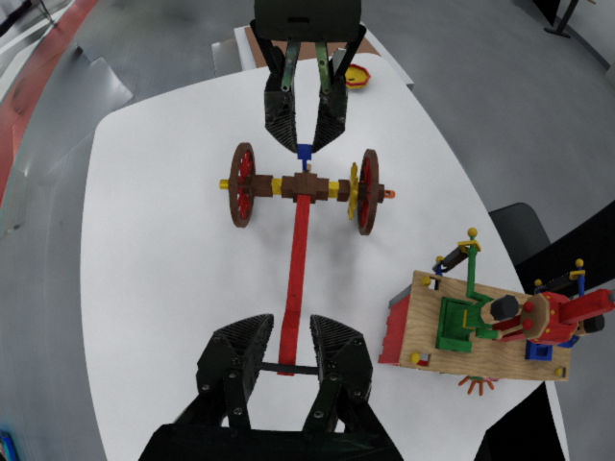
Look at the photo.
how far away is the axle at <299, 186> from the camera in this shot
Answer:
33.1 centimetres
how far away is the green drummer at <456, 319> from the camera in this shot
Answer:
20.7 centimetres
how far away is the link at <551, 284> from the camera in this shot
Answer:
22.3 centimetres
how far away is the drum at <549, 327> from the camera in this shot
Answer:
14.2 centimetres
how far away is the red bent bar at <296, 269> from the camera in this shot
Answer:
29.4 centimetres
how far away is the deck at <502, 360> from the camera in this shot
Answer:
20.6 centimetres
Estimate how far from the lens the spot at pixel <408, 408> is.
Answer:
28.6 centimetres
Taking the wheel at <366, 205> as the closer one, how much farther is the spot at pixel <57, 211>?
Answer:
96.2 centimetres
